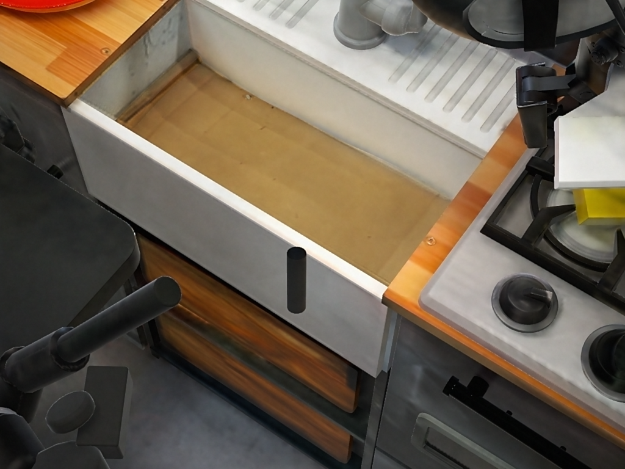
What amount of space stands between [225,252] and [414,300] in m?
0.209

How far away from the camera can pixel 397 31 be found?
2.832 ft

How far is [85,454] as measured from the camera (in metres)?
0.444

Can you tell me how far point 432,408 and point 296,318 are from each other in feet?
0.476

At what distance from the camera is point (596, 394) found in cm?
72.8

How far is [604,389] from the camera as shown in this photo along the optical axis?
727 millimetres

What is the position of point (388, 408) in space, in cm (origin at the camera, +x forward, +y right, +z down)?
(98.1, 7.3, 16.6)

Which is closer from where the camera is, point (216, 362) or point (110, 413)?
point (110, 413)

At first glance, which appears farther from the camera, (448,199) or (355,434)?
(355,434)

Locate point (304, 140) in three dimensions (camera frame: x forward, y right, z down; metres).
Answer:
(0.975, -0.007, -0.089)

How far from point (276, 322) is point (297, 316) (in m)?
0.107

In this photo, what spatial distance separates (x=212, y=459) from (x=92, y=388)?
86.6 cm

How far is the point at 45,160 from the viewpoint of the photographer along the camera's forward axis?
104.5cm

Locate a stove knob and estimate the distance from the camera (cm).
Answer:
(525,300), 74.9 cm

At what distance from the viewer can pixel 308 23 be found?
92.4 centimetres

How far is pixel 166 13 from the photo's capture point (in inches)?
37.41

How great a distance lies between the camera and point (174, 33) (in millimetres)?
980
